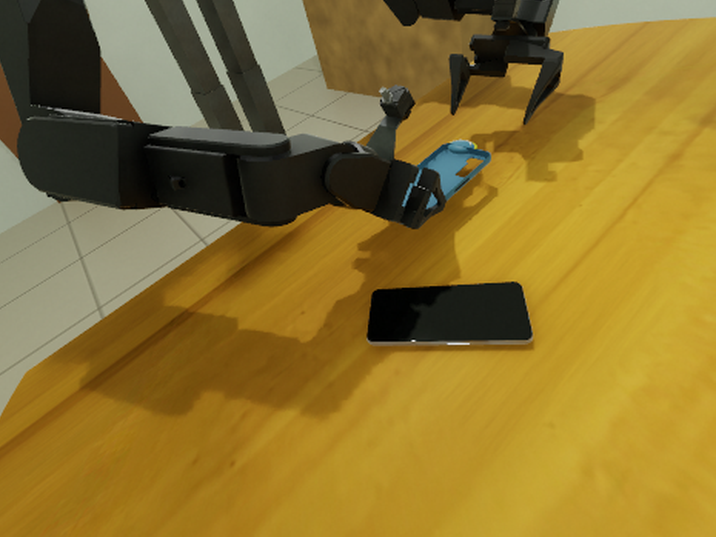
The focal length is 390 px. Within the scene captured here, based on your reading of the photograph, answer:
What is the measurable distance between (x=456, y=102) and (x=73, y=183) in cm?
52.5

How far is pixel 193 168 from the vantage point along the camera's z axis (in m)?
0.354

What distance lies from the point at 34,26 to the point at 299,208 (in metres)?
0.360

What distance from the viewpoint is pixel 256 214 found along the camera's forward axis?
35.4 cm

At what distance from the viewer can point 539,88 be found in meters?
0.537

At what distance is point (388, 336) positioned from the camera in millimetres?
419

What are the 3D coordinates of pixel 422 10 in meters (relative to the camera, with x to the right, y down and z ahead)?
(0.117, -0.477, 0.726)

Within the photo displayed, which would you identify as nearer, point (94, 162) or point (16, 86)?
point (94, 162)

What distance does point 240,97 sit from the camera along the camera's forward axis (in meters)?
0.859

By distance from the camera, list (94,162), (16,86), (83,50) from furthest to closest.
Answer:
(83,50)
(16,86)
(94,162)

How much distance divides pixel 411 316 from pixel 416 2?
24.06 inches

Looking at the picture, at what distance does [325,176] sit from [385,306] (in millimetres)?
167

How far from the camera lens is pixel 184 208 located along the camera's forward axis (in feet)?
1.304

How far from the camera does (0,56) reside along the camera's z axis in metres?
0.408

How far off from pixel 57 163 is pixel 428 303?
1.380ft

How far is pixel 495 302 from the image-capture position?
419mm

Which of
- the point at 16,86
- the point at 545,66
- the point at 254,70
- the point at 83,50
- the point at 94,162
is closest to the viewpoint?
the point at 94,162

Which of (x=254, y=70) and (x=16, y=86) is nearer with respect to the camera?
(x=16, y=86)

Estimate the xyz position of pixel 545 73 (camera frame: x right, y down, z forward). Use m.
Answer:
(0.242, -0.255, 0.528)

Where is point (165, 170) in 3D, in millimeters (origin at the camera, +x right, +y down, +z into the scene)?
(-191, -98, 369)

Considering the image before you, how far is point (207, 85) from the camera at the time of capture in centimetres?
74.7

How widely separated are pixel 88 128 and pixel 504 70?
552 millimetres

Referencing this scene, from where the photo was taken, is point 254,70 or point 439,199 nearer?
point 439,199
